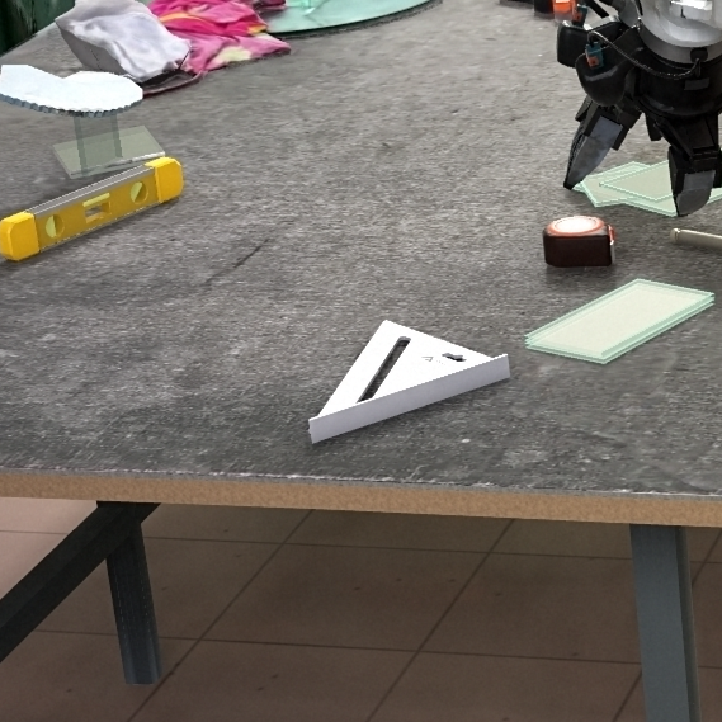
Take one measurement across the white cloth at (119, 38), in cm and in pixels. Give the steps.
True span ≈ 9.4 cm
Opposite edges: (95, 68), (147, 7)
Span in pixels = sqrt((147 - 95)^2 + (68 - 7)^2) = 80 px
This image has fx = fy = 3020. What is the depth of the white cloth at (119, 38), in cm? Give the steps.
Depth = focal length * true span / span in pixels = 3020 * 9.4 / 80 = 354.9 cm
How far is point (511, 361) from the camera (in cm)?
253.9
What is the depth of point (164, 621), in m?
3.961
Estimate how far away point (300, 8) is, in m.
3.703
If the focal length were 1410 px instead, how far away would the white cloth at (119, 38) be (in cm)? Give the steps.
Depth = focal length * true span / span in pixels = 1410 * 9.4 / 80 = 165.7 cm
